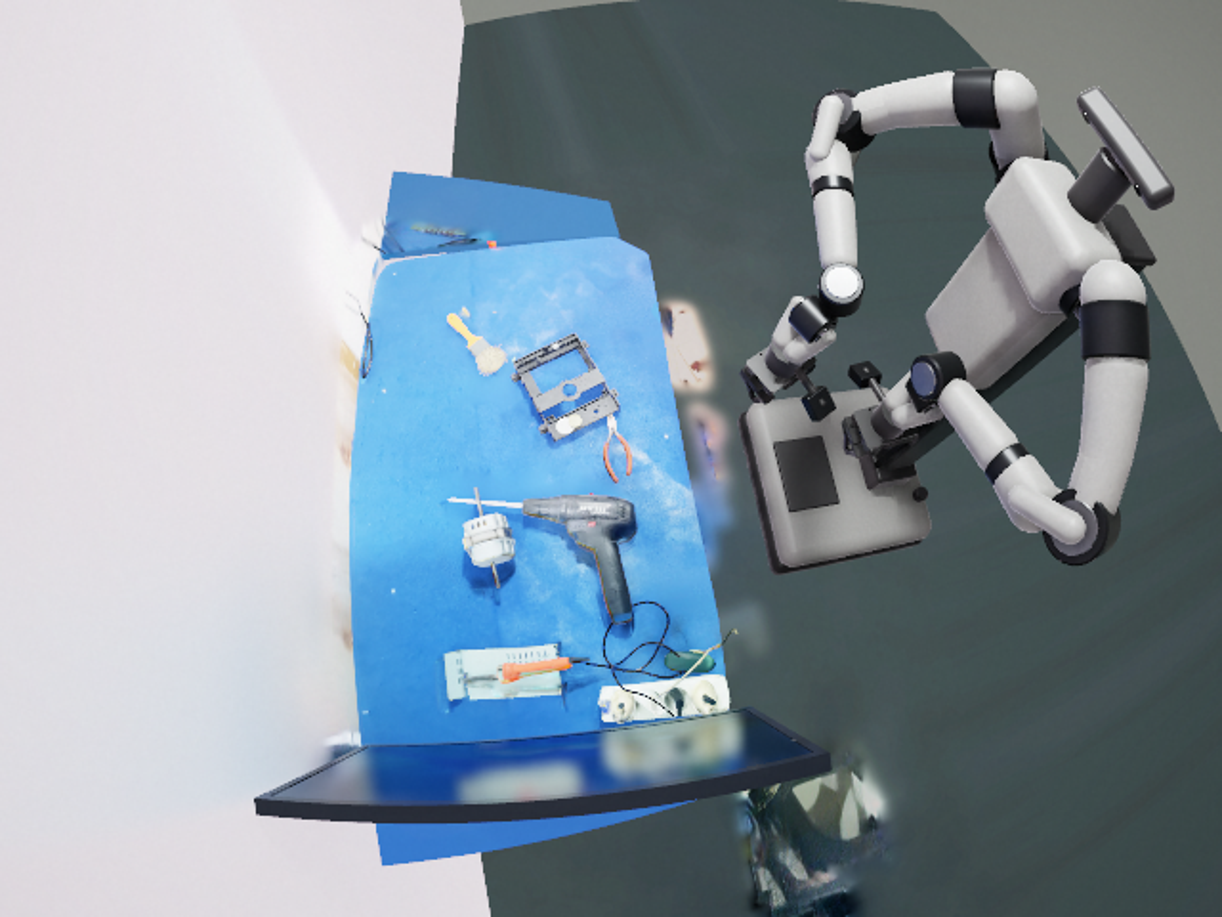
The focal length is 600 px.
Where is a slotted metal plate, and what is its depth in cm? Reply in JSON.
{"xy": [459, 660], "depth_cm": 90.2}
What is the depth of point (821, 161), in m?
0.767
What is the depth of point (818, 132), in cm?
75.1
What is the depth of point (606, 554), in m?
0.920
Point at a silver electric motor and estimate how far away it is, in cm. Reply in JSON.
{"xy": [485, 535], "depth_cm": 90.1}
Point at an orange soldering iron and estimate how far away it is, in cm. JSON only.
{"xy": [529, 669], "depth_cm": 87.1}
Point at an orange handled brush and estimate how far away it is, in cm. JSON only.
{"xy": [484, 350], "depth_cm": 107.8}
